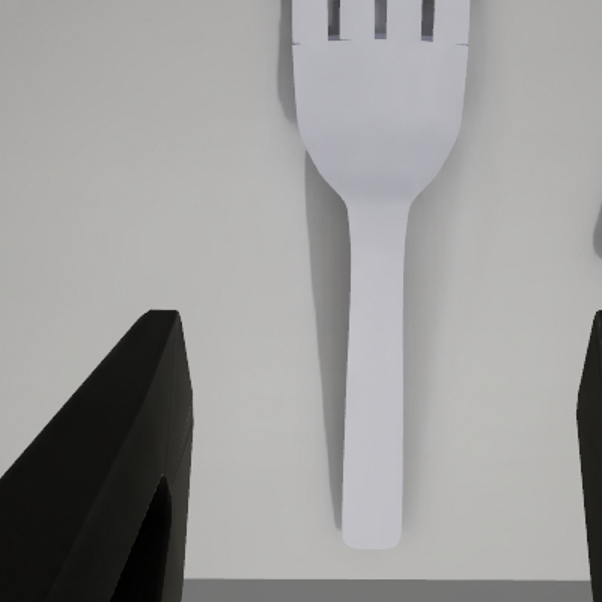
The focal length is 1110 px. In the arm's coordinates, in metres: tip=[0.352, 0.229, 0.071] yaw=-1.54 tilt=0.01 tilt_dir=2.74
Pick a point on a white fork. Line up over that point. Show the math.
White fork: at (361, 85)
Going straight down, the gripper lands at: (380, 23)
Gap right in the image ≈ -0.002 m
Gap up in the image ≈ -0.008 m
Image right, in the arm's axes = (cos(yaw), sin(yaw)) = (cos(-1.54), sin(-1.54)) = (0.031, -1.000)
Image up, in the arm's axes = (-sin(yaw), cos(yaw)) = (1.000, 0.031)
Move = gap right × image right + gap up × image up = -0.002 × (0.031, -1.000) + (-0.008) × (1.000, 0.031) = (-0.008, 0.002) m
Goal = tip + move = (0.352, 0.229) + (-0.008, 0.002) = (0.344, 0.231) m
Distance to move = √((-0.008)² + 0.002²) = 0.008 m
Lined up already (within 0.02 m)? 0.008 < 0.02, so yes
